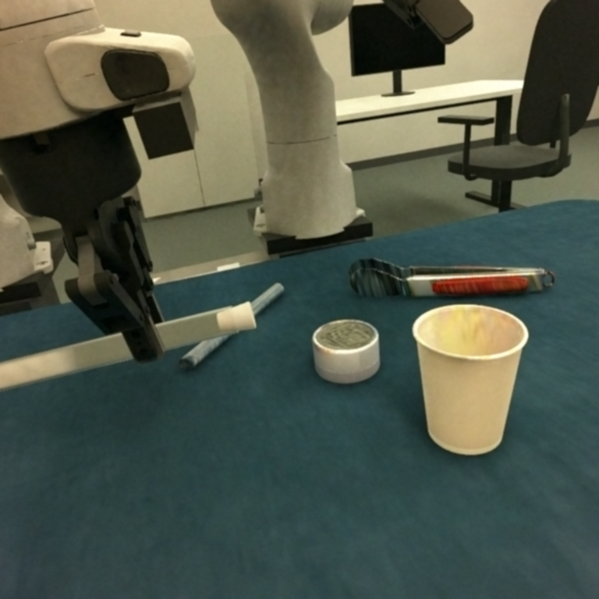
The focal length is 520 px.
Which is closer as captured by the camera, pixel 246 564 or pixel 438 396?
pixel 246 564

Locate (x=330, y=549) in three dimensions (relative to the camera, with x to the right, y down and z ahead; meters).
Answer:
(0.018, 0.150, 0.310)

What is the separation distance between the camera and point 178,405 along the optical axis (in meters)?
0.459

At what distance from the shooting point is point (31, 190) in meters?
0.286

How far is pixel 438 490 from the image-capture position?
0.342 metres

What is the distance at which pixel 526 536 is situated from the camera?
0.998ft

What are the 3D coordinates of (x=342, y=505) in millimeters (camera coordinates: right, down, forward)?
(28, 135, 339)

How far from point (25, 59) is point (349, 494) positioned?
312 mm

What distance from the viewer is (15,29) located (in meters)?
0.239

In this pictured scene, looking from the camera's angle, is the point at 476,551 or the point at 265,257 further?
the point at 265,257

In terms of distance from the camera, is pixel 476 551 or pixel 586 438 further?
pixel 586 438

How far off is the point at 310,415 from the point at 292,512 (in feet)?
0.329

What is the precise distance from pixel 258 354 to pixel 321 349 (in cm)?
9.1

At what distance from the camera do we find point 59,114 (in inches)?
10.29

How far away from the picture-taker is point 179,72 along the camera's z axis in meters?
0.268

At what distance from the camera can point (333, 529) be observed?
32.2 centimetres

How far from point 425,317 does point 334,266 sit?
34.6 centimetres

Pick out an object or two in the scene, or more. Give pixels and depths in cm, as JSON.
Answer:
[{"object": "white paper cup", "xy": [473, 409], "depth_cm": 34.5}, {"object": "white stopper", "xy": [243, 324], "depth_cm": 38.4}, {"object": "clear test tube", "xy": [91, 359], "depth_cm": 37.9}, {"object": "small white jar", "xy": [355, 339], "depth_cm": 46.6}]
